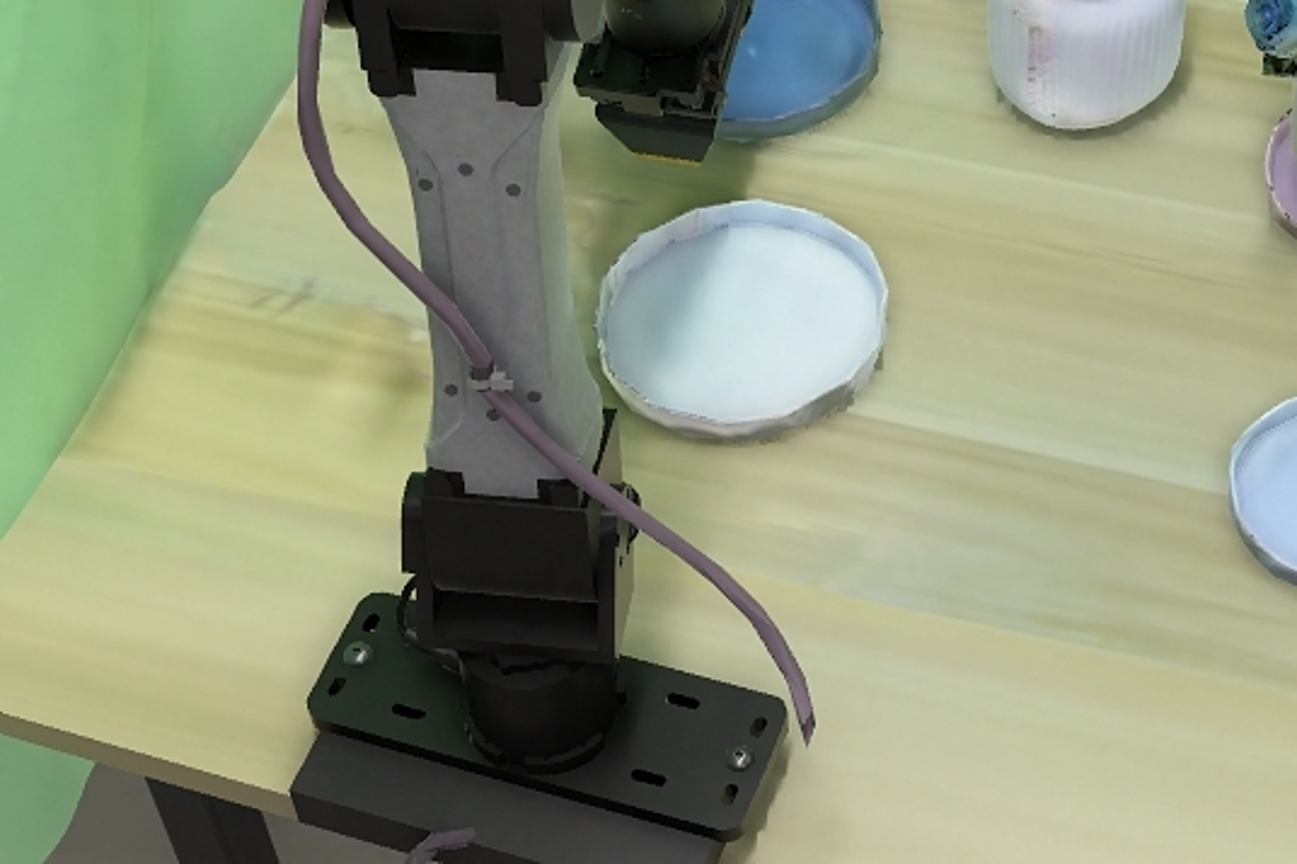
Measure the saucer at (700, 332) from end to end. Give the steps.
Physical size ≈ 14.1 cm
Edge pixels: (595, 319), (885, 319)
Apparent size = 885 − 595 = 290 px
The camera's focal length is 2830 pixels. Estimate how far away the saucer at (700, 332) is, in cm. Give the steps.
Distance from the camera = focal length × physical size / apparent size = 2830 × 14.1 / 290 = 137.6 cm
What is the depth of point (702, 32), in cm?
132.6
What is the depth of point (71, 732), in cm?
124.0
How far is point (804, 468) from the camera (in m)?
1.315
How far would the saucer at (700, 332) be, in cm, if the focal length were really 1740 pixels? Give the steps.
Distance from the camera = focal length × physical size / apparent size = 1740 × 14.1 / 290 = 84.6 cm
